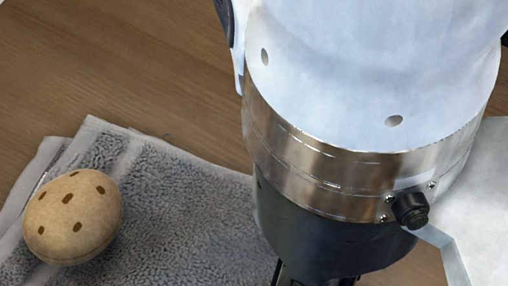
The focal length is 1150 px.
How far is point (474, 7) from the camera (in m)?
0.321
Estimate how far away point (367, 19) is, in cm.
32.2
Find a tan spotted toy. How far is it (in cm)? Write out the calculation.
Pixel: (90, 201)
Endpoints: (29, 247), (118, 188)
Size in the image = √((118 − 29)² + (247 − 188)²) = 107 px
True size ≈ 5.5 cm
Depth = focal length × true size ÷ size in the image = 1150 × 5.5 ÷ 107 = 59.1 cm
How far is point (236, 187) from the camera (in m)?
0.622
